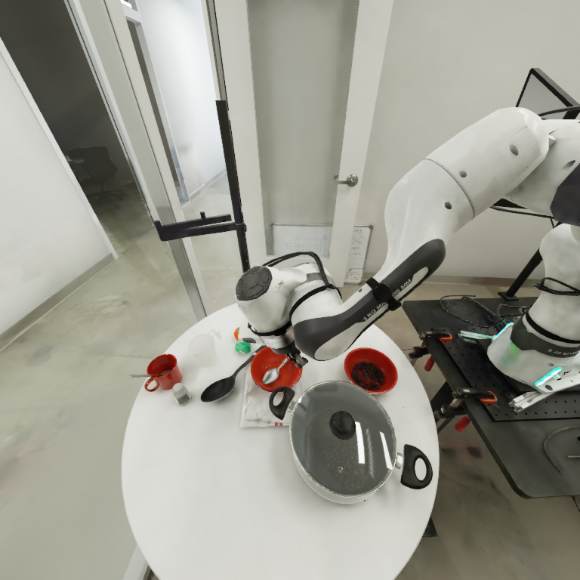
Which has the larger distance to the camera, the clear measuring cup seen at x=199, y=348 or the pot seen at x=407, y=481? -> the clear measuring cup
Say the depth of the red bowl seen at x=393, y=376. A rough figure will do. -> approx. 0.73 m
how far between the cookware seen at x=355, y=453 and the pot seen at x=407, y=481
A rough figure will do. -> approx. 0.11 m
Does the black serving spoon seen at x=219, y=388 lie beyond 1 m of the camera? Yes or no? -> no
